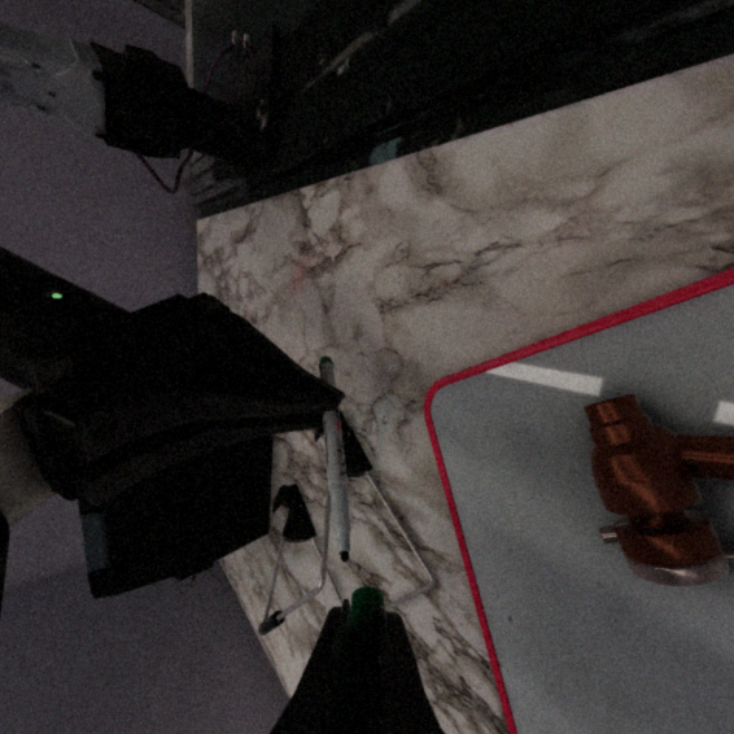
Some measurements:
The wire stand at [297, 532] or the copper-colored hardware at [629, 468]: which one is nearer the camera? copper-colored hardware
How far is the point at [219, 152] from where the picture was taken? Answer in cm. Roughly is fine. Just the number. 45
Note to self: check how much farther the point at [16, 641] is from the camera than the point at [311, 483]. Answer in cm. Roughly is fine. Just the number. 17
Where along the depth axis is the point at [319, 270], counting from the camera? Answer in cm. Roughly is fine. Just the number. 36
